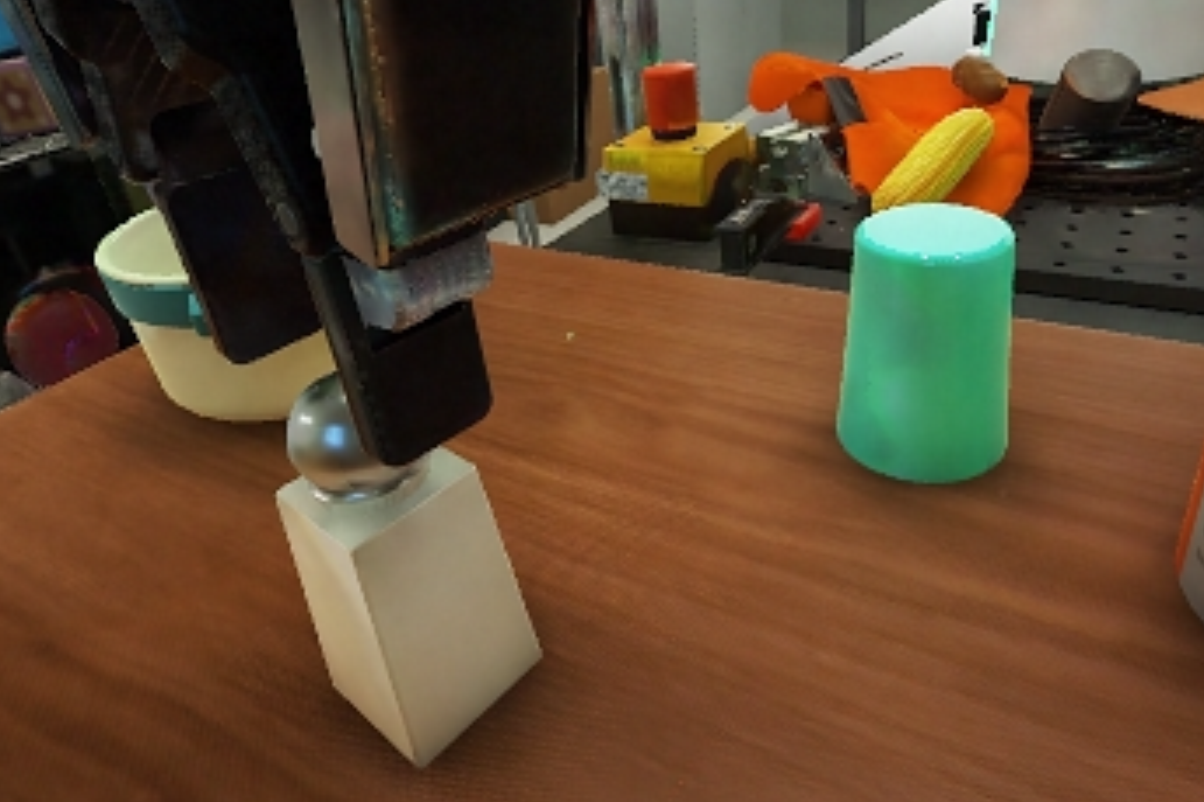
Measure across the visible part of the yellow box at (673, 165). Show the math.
Physical size ≈ 10.9 cm
Opposite edges: (673, 63), (673, 240)
Size in the image = 240 - 63 = 177 px
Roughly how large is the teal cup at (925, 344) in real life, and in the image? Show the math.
Physical size ≈ 7.7 cm
Opposite edges: (920, 482), (931, 203)
Size in the image = √((931 - 920)² + (482 - 203)²) = 279 px
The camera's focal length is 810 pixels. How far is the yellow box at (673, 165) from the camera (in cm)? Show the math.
Distance from the camera = focal length · physical size / size in the image = 810 · 10.9 / 177 = 49.9 cm
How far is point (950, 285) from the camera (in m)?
0.200
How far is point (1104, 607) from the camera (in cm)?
18.4
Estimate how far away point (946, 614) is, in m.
0.187
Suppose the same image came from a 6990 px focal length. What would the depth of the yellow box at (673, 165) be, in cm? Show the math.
Distance from the camera = focal length · physical size / size in the image = 6990 · 10.9 / 177 = 430.5 cm
